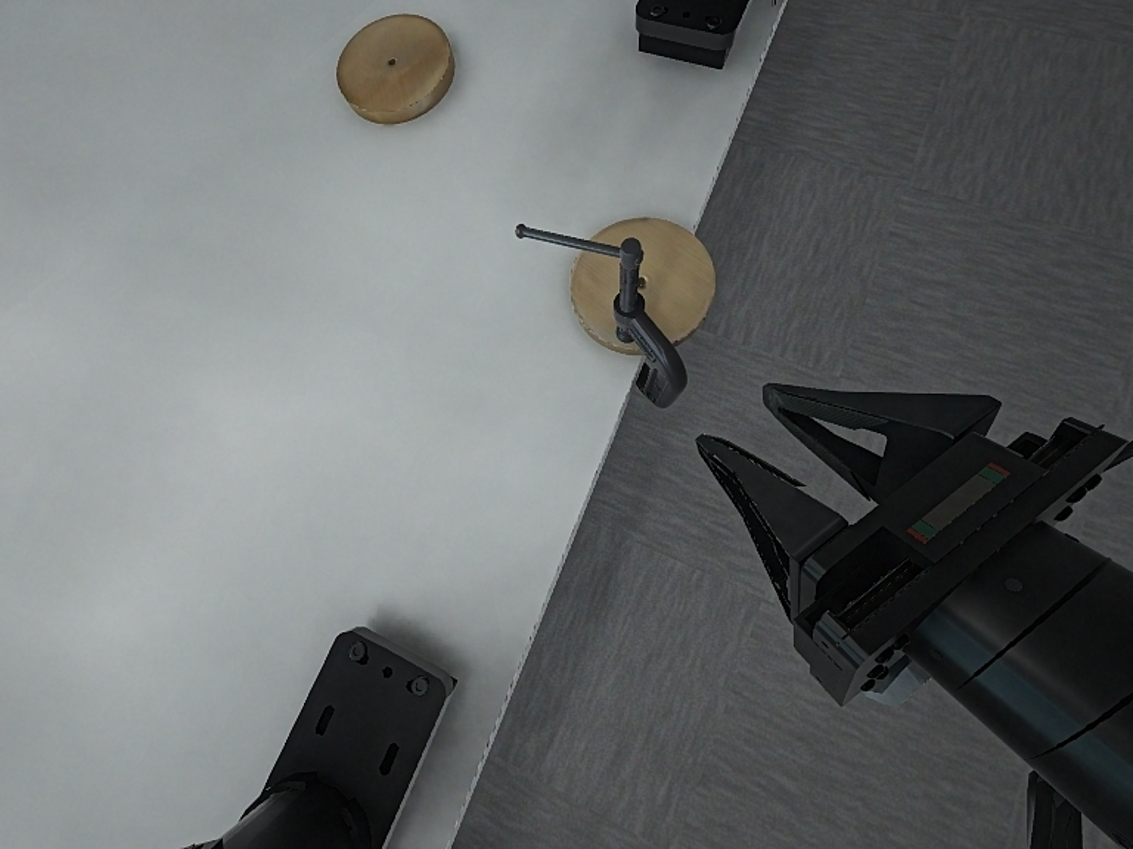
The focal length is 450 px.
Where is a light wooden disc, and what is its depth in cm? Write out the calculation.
Position in the image: (406, 77)
Edge pixels: (343, 95), (449, 42)
Apparent span = sqrt((449 - 343)^2 + (95 - 42)^2) = 119 px
Real span ≈ 8.9 cm
Distance from the camera = focal length * real span / apparent span = 450 * 8.9 / 119 = 33.7 cm
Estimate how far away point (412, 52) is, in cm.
33.9
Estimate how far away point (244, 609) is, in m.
0.280
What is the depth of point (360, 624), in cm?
27.0
